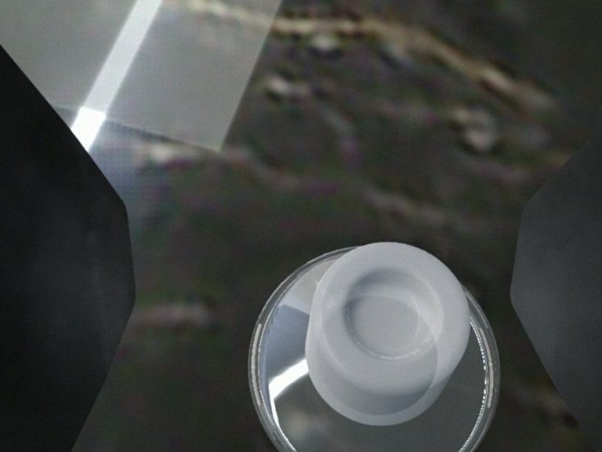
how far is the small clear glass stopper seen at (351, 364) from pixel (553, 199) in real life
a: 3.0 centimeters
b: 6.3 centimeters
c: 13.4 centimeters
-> a
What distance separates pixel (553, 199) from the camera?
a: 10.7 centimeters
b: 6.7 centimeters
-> b
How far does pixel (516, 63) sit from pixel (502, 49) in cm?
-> 0.4 centimeters
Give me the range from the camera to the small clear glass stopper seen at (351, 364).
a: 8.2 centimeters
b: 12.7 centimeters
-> a
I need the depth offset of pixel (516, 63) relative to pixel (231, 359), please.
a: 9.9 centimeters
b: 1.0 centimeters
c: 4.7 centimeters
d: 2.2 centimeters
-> d
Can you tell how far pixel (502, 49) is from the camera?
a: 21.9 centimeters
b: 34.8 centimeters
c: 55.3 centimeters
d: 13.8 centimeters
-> d
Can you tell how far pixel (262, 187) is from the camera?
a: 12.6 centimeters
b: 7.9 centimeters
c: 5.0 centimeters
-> a
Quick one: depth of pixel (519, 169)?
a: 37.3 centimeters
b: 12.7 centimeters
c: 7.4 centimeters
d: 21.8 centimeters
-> b
